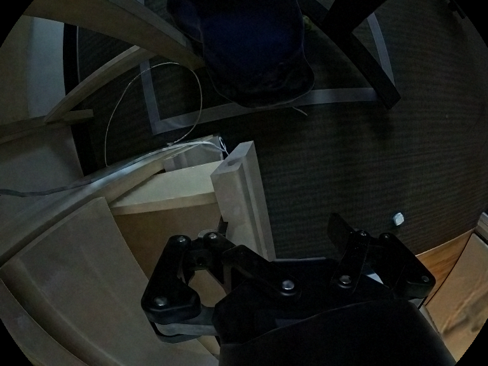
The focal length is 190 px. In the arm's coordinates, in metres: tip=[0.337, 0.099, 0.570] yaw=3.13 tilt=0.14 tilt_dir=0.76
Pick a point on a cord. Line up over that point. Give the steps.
Cord: at (70, 186)
Spot straight below the gripper: (271, 140)
Offset right in the image ~ -0.284 m
Offset up in the image ~ 0.008 m, after correcting for the viewing angle (in raw pixels, the point is below the landing spot)
Image right, in the arm's axes = (cos(yaw), sin(yaw)) = (cos(3.13), sin(3.13)) = (-1.000, 0.012)
Image up, in the arm's axes = (-sin(yaw), cos(yaw)) = (-0.012, -1.000)
Move = offset right * image right + offset up * image up = -0.284 * (-1.000, 0.012) + 0.008 * (-0.012, -1.000) = (0.284, -0.011) m
New position = tip + move = (0.337, 0.099) + (0.284, -0.011) = (0.621, 0.088) m
Distance to move = sqrt(0.284**2 + (-0.011)**2) = 0.284 m
Lined up already (within 0.02 m)? 0.284 >= 0.02, so no
